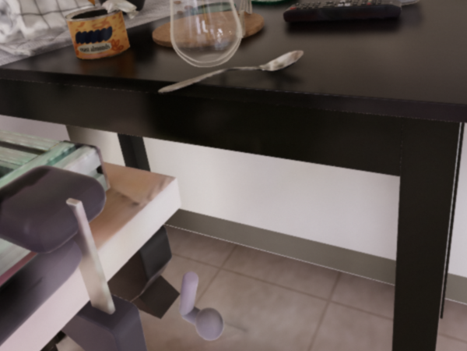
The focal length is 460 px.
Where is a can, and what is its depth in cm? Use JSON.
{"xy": [110, 34], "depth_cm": 67.7}
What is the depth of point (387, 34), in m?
0.609
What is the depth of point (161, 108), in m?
0.601
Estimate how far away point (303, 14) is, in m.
0.712
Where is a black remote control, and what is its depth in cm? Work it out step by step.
Position in the image: (391, 8)
Edges: (284, 12), (400, 7)
Size in pixels = sqrt((400 - 284)^2 + (12 - 7)^2) = 116 px
Physical size ≈ 17.0 cm
Distance from the camera = focal length * physical size / size in pixels = 460 * 17.0 / 116 = 67.4 cm
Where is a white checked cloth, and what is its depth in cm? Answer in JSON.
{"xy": [47, 14], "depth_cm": 83.2}
